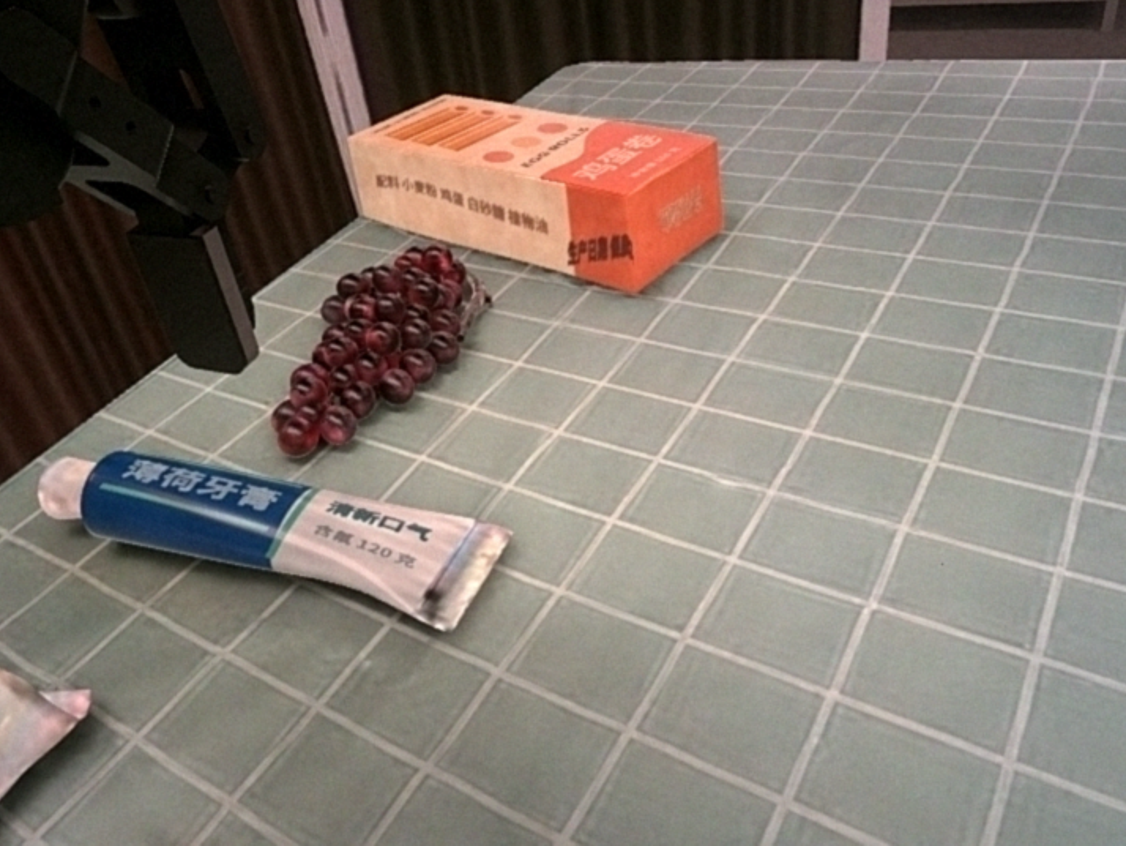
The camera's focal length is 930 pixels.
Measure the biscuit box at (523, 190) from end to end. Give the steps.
Real size ≈ 23.3 cm
Opposite edges: (353, 164), (723, 222)
Apparent size = √((723 - 353)² + (222 - 164)²) = 375 px
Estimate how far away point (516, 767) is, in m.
0.273
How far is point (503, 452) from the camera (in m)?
0.394
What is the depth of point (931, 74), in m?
0.665
